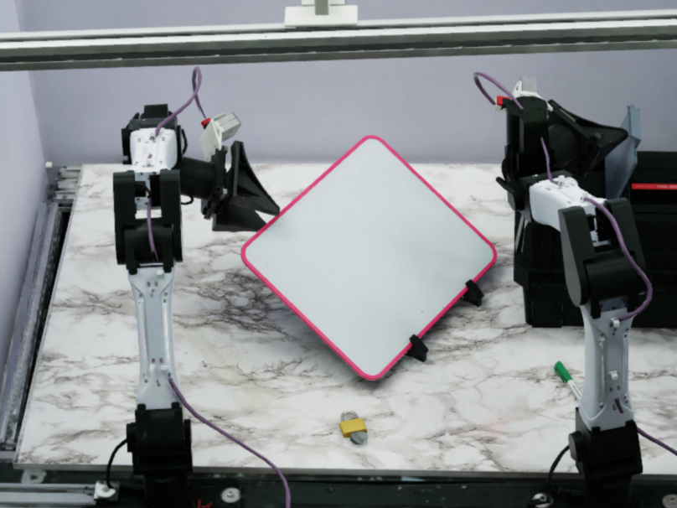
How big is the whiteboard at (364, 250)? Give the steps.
Actual span ≈ 28.1 cm
Opposite edges: (303, 190), (436, 321)
Apparent span = √((436 − 303)² + (321 − 190)²) = 187 px
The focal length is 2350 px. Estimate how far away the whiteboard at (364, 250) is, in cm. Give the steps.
Depth = focal length × actual span / apparent span = 2350 × 28.1 / 187 = 353.1 cm
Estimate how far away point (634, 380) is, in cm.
343.1
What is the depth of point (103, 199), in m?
3.834
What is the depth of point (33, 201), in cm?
383.8
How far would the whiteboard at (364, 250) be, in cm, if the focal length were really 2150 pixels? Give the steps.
Depth = focal length × actual span / apparent span = 2150 × 28.1 / 187 = 323.1 cm
